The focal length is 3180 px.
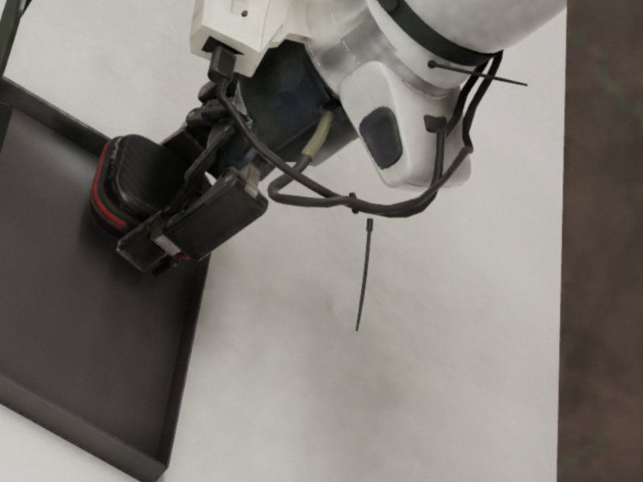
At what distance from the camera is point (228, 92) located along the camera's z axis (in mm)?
1891

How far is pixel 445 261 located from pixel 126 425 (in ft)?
1.213

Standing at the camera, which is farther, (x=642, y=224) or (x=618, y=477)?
(x=642, y=224)

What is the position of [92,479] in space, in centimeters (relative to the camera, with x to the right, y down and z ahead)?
(-12.4, 12.9, 172.1)

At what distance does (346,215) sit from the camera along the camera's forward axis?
6.695 ft

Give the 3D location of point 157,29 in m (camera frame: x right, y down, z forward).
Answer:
(-0.106, -0.137, 2.059)

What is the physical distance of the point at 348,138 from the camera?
5.855ft

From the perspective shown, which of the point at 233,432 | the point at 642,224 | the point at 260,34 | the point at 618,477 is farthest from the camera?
the point at 233,432

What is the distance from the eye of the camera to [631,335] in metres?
0.944

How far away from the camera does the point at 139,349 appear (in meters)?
1.819

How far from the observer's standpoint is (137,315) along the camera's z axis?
1840mm

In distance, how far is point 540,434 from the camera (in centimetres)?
200.1

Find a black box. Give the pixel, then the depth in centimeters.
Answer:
(93, 360), 178.9 centimeters

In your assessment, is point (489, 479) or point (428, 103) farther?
point (489, 479)

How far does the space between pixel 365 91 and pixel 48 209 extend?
231 millimetres

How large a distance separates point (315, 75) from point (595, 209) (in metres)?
0.750

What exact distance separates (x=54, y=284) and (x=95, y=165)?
0.411 ft

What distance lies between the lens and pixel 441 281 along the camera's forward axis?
80.84 inches
